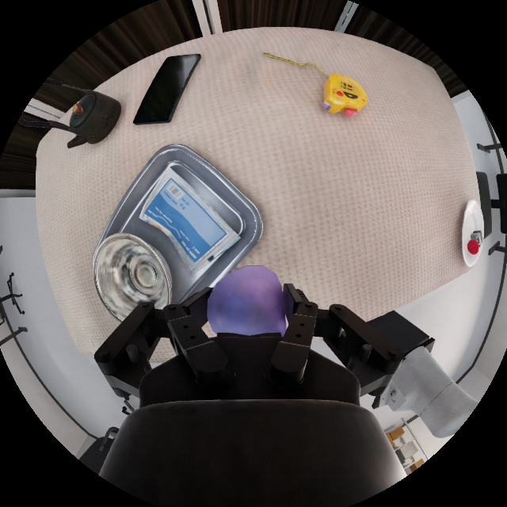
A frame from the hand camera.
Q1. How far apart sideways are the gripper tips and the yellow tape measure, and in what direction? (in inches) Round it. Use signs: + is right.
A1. +5

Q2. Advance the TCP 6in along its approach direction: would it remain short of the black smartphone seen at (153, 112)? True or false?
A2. false

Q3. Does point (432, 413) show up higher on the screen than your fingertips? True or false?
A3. false

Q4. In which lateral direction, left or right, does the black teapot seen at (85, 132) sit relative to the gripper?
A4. left

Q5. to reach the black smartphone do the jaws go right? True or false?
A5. false

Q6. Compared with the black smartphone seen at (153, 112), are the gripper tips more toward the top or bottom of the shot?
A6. bottom

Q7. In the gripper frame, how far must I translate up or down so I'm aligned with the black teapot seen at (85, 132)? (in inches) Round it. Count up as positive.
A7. +9

